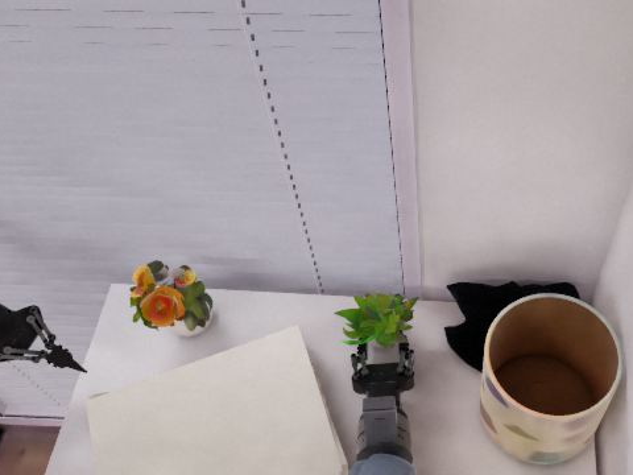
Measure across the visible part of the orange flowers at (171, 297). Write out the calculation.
Actual size: about 14.0 cm
Edge pixels: (129, 289), (212, 306)
Size in the image = sqrt((212 - 129)^2 + (306 - 289)^2) = 85 px
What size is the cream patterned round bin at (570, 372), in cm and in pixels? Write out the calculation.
Actual size: about 24.8 cm
Edge pixels: (506, 451), (581, 301)
Size in the image = sqrt((581 - 506)^2 + (451 - 301)^2) = 168 px
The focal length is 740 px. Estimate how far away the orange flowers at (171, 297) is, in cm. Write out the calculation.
Depth = focal length * actual size / size in the image = 740 * 14.0 / 85 = 121.9 cm
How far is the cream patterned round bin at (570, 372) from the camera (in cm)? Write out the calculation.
Depth = focal length * actual size / size in the image = 740 * 24.8 / 168 = 109.2 cm
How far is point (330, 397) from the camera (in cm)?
114.3
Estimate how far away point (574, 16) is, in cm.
74.7
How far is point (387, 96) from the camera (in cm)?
85.3
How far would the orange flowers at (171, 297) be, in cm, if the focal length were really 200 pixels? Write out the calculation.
Depth = focal length * actual size / size in the image = 200 * 14.0 / 85 = 32.9 cm
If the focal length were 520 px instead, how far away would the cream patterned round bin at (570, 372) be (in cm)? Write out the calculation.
Depth = focal length * actual size / size in the image = 520 * 24.8 / 168 = 76.8 cm
